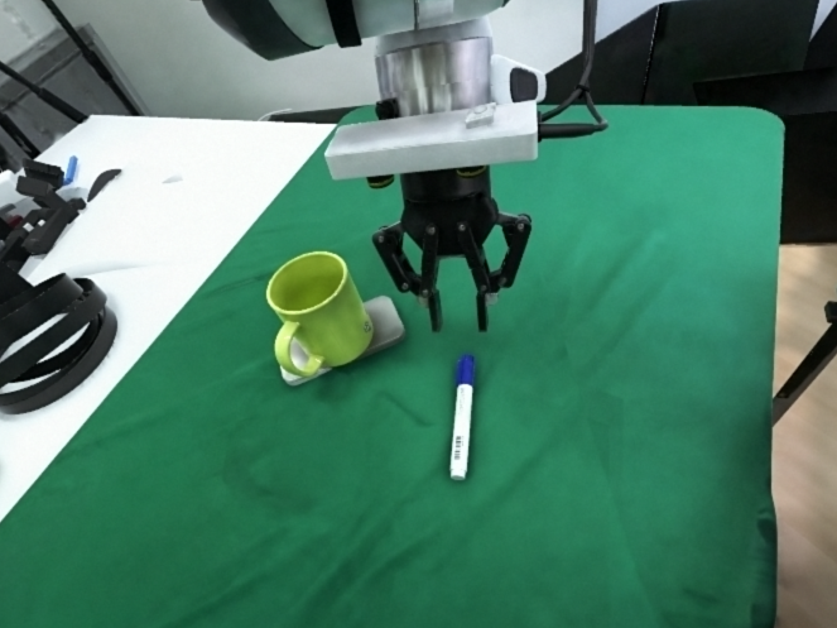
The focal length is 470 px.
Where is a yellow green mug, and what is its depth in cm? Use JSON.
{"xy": [337, 307], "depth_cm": 46.0}
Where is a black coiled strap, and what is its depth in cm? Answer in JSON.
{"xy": [44, 398], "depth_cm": 62.5}
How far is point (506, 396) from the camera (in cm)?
46.6
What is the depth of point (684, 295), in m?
0.491
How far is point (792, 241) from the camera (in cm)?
136.8
